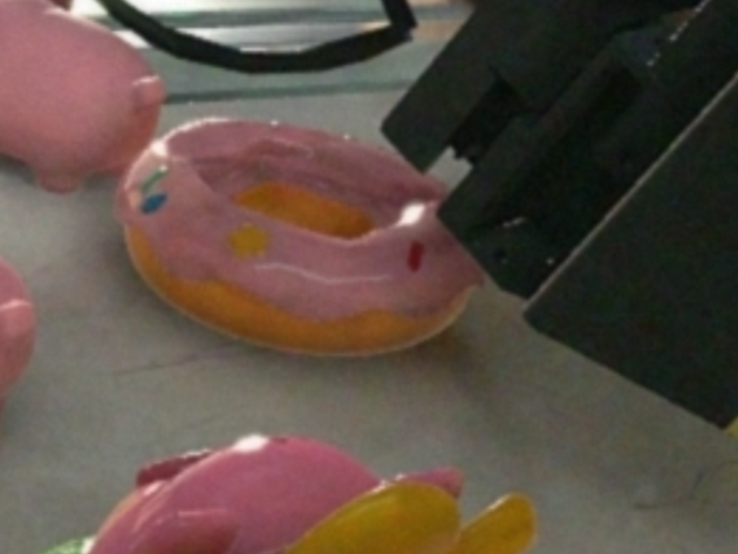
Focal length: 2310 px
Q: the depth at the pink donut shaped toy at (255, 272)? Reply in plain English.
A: It's roughly 14.4 in from the lens.
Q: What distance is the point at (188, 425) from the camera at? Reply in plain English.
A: Roughly 13.7 in.
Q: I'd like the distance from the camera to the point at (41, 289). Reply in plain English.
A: Estimated at 15.0 in.
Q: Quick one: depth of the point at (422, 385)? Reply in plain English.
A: I'd say 14.8 in.
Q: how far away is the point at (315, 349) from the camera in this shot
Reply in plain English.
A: I'd say 14.7 in.
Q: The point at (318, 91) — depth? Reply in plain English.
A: It's about 21.1 in away.
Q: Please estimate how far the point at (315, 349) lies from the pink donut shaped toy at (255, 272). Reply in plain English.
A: 0.7 in
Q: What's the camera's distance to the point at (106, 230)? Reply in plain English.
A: Its depth is about 16.0 in.
